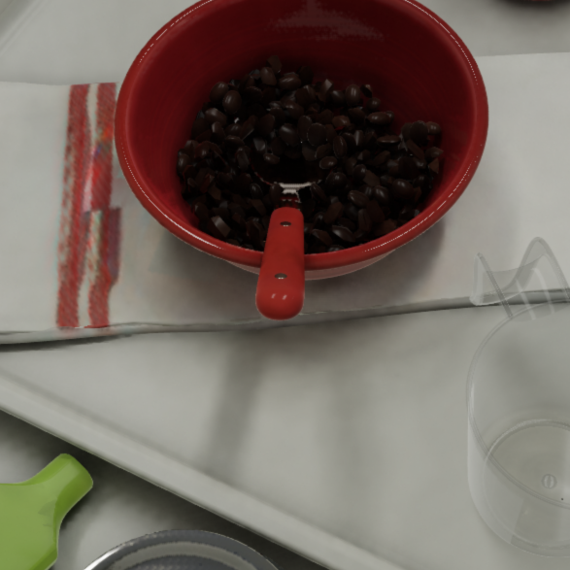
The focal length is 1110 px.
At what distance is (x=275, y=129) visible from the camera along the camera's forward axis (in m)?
0.541

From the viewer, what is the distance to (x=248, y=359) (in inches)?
19.49

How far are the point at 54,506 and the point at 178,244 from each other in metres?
0.138

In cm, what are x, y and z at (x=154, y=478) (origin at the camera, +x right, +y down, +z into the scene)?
(-5.2, 7.7, 44.2)

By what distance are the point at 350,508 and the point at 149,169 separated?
17.2cm

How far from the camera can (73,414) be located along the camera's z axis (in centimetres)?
46.0

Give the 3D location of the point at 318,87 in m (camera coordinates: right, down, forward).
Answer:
(0.017, -0.098, 0.554)

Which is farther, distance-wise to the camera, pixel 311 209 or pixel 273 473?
pixel 311 209

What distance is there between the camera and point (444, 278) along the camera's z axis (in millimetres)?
506

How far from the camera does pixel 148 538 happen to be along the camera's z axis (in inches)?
16.51

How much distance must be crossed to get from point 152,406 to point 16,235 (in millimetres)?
108

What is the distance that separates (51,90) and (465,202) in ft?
0.708

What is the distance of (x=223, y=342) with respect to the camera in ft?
1.641

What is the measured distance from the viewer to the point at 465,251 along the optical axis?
1.678 feet

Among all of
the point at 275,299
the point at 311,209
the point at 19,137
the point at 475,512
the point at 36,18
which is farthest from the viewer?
the point at 36,18

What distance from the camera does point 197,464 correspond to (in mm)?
471

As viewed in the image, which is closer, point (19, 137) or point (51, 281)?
point (51, 281)
